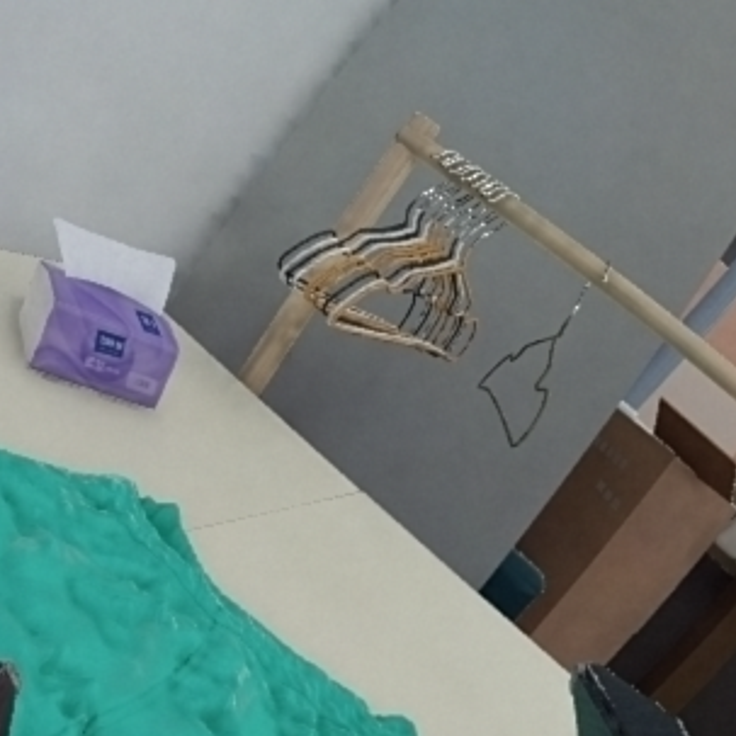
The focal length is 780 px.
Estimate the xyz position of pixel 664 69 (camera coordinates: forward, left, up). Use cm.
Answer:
(106.4, -44.4, 46.1)

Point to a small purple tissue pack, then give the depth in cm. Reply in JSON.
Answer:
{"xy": [71, 314], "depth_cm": 55.0}

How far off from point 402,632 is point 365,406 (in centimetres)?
59.8

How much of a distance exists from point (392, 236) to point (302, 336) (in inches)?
12.91

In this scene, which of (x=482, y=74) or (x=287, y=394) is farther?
(x=287, y=394)

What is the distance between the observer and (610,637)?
5.383ft

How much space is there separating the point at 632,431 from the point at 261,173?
0.885m

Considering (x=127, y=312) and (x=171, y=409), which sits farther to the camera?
(x=171, y=409)

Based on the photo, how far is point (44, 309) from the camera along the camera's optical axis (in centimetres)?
55.2

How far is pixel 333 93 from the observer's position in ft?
3.062

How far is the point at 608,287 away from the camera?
2.336ft

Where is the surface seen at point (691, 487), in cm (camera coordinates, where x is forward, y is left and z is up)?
(151.1, -67.6, -24.0)

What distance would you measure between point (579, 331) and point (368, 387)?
1.178 feet

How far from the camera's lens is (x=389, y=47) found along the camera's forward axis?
3.050ft

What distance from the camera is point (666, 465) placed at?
1447 mm

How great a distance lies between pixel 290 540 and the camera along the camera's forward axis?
1.910 ft

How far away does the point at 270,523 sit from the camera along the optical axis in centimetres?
58.7
